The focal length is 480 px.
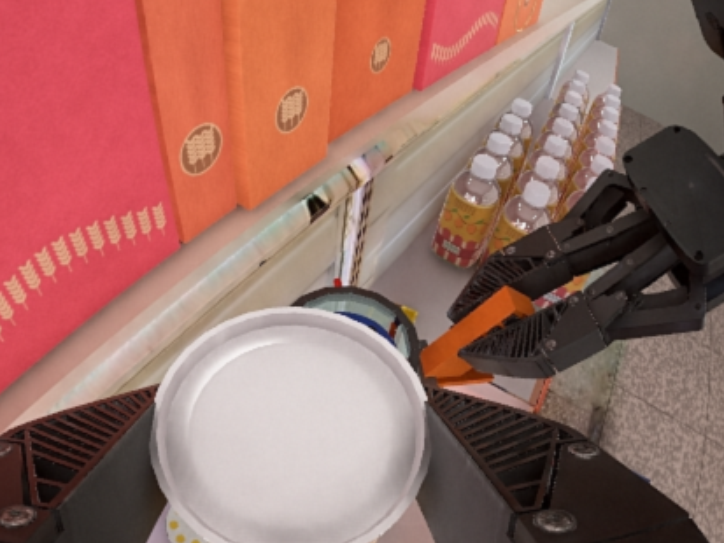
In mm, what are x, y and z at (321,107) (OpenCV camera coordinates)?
(-39, -170, 479)

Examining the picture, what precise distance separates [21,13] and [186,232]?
25.3 centimetres

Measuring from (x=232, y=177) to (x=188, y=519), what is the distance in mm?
393

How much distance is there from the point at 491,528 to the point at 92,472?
0.06 metres

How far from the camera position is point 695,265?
184 mm

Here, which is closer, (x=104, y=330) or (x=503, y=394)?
(x=104, y=330)

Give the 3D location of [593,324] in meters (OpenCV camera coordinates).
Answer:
(0.111, 0.024, 0.212)

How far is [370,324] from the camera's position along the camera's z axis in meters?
0.27

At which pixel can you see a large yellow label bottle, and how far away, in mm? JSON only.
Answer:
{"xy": [468, 191], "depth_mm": 631}

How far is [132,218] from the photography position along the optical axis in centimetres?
35.0

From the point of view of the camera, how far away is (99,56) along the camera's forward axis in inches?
9.92

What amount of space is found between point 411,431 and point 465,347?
15.3 cm

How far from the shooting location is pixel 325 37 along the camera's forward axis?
421 mm

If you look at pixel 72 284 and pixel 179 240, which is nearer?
pixel 72 284

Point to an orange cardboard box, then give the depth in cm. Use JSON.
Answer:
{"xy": [277, 135], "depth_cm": 44.0}

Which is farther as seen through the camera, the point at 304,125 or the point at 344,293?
the point at 304,125

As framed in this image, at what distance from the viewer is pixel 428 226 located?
2.551 feet

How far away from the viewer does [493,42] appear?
870mm

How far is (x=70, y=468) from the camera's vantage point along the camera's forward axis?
0.06 m
